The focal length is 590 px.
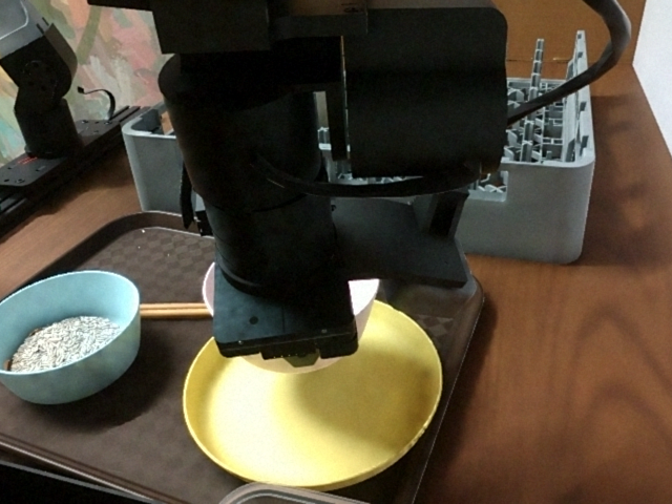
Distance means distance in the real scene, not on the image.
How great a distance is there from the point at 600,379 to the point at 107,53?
133.9 centimetres

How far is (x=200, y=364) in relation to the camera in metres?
0.452

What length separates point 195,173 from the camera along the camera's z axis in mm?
237

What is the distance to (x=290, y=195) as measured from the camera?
24.2cm

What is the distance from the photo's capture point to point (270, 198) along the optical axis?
0.239 meters

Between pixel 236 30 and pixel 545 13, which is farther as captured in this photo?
pixel 545 13

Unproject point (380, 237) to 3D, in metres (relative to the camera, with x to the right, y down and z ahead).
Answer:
(0.022, -0.007, 0.295)

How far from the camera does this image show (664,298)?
510 millimetres

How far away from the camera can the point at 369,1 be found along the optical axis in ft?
0.695

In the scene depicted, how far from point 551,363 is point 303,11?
354 millimetres

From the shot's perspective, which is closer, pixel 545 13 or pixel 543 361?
pixel 543 361

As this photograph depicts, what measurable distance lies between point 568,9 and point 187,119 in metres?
1.001

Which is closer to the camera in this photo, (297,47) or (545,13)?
(297,47)

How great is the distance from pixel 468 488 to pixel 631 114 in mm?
688

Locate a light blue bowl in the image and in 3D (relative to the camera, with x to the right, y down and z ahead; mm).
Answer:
(111, 297), at (-193, 39, 517)

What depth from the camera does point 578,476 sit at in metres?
0.374

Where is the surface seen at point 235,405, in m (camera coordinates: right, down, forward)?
(-0.073, 0.113, 0.436)

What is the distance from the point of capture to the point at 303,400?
436 millimetres
